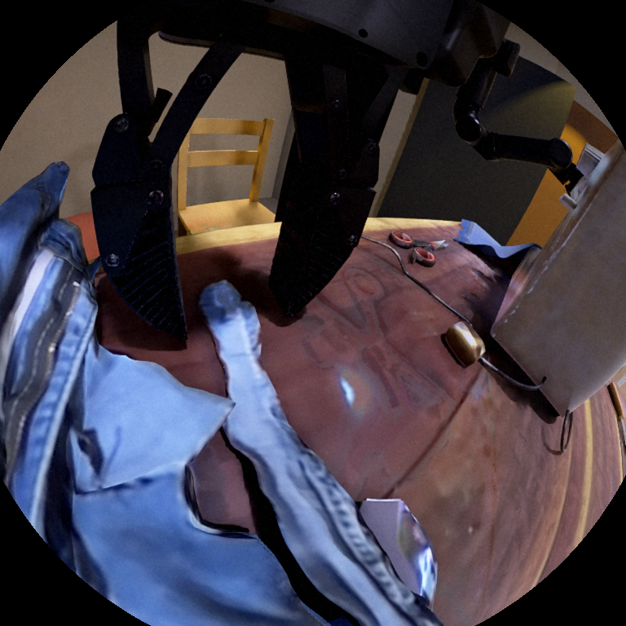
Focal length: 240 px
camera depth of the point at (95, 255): 57 cm
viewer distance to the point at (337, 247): 11 cm
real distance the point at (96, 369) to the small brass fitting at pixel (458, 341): 21 cm
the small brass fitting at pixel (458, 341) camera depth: 15 cm
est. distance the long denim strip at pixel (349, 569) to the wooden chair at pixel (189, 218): 111 cm
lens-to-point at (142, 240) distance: 7 cm
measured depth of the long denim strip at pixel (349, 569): 4 cm
